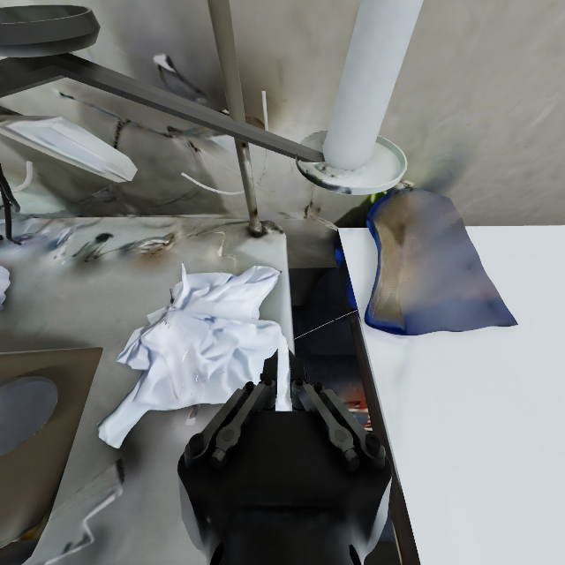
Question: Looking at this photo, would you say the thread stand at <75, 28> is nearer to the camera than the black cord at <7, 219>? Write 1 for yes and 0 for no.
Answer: 1

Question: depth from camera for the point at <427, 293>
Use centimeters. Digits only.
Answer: 22.5

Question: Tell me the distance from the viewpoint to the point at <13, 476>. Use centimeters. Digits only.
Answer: 14.3

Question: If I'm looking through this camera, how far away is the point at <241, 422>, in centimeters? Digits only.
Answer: 8.7

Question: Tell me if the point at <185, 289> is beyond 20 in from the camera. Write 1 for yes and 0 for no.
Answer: 0

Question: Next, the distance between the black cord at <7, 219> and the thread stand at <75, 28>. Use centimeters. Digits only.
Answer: 31.2

